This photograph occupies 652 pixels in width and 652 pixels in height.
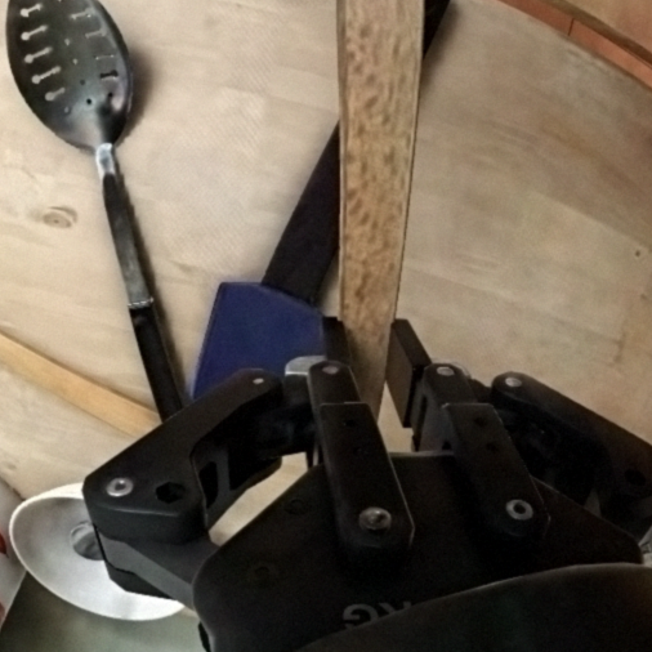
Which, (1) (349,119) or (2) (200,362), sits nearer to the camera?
(1) (349,119)

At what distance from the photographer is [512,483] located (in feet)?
0.265

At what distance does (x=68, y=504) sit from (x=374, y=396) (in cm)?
27.6

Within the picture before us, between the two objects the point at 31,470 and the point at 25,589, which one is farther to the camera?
the point at 25,589

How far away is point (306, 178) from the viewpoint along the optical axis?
246 mm

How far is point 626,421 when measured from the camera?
0.326 metres

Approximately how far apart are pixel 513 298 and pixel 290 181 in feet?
0.485

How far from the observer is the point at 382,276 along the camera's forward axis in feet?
0.517

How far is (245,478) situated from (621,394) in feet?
1.026

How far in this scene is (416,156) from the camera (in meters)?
0.245

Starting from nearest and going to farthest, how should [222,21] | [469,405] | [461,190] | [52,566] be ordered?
1. [469,405]
2. [222,21]
3. [461,190]
4. [52,566]

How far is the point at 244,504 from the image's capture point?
0.333 m

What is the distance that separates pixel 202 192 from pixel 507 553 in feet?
0.743

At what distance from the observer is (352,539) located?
0.069m

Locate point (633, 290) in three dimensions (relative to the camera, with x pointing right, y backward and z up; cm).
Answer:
(20.7, -28.2, 2.5)

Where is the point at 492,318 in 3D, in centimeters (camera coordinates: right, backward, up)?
(10.2, -28.4, 0.5)

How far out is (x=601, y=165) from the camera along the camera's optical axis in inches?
9.81
